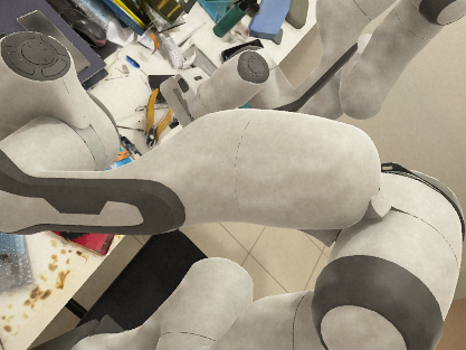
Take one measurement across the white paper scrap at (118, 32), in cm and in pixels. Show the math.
Physical span ~ 7.0 cm
Endpoints: (107, 26), (132, 41)
Span in pixels = sqrt((132 - 107)**2 + (41 - 26)**2) = 29 px
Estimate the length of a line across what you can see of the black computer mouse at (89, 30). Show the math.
Physical span ~ 11.4 cm
Endpoints: (67, 7), (103, 44)
Span in pixels = sqrt((103 - 67)**2 + (44 - 7)**2) = 52 px
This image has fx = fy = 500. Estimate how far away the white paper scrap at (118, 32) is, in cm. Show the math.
Distance from the camera = focal length * physical span / span in pixels = 500 * 7.0 / 29 = 120.7 cm
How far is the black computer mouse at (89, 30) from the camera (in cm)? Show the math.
Distance from the camera = focal length * physical span / span in pixels = 500 * 11.4 / 52 = 109.6 cm
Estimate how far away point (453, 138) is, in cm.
247.7
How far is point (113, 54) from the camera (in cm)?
119.8
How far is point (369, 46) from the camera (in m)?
1.130
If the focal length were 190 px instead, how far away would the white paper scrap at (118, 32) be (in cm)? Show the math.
Distance from the camera = focal length * physical span / span in pixels = 190 * 7.0 / 29 = 45.9 cm
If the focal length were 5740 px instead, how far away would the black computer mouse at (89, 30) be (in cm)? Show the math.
Distance from the camera = focal length * physical span / span in pixels = 5740 * 11.4 / 52 = 1258.4 cm
